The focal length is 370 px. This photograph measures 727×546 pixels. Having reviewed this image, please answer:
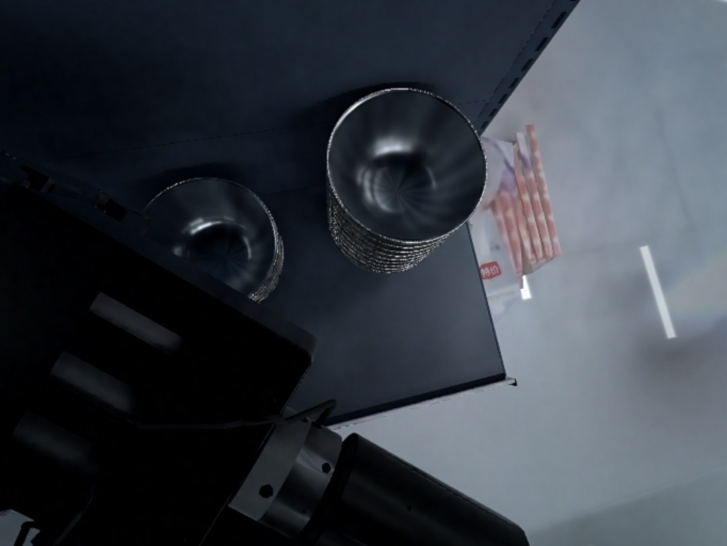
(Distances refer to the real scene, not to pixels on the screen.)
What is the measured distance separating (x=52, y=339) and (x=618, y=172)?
195.8 centimetres

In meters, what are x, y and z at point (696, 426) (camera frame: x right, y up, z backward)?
(1.355, -0.623, -1.426)

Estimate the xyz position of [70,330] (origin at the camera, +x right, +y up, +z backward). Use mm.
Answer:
(-103, -20, -135)

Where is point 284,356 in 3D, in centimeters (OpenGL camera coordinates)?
(-2.9, -3.1, -13.8)

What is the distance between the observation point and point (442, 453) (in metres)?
1.334

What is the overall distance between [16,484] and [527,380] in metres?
1.520

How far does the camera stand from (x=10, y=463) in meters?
0.134

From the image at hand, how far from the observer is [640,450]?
1392mm

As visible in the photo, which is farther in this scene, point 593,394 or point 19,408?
point 593,394

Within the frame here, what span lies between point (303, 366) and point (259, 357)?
0.016 m

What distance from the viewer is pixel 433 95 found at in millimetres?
334

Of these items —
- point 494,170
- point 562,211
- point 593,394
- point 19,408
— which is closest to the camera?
point 19,408

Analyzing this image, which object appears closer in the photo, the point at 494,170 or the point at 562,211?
the point at 494,170

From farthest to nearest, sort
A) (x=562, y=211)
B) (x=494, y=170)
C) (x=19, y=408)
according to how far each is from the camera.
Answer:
(x=562, y=211), (x=494, y=170), (x=19, y=408)

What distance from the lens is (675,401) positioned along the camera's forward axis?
143.6 cm

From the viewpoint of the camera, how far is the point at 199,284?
0.470 feet

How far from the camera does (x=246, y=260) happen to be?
447 mm

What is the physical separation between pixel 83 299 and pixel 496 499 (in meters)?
1.562

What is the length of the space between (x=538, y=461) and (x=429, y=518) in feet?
4.946

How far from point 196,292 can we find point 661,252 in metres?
1.946

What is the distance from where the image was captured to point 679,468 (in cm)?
139.2

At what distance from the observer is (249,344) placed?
137mm

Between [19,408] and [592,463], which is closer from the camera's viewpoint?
[19,408]
